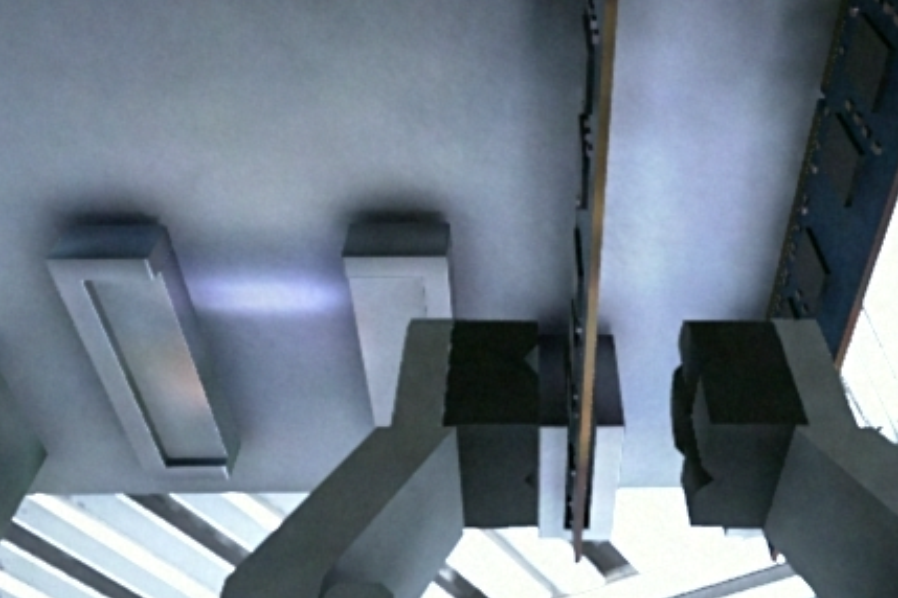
tool tip to the surface at column 838, row 70 along axis = 0.037 metres.
hand lateral shift for the surface at column 838, row 70 = Right 0.034 metres.
fingertips to the surface at column 804, row 216 along approach axis = 0.036 metres.
side shift to align with the surface at column 804, row 216 = Right 0.035 metres.
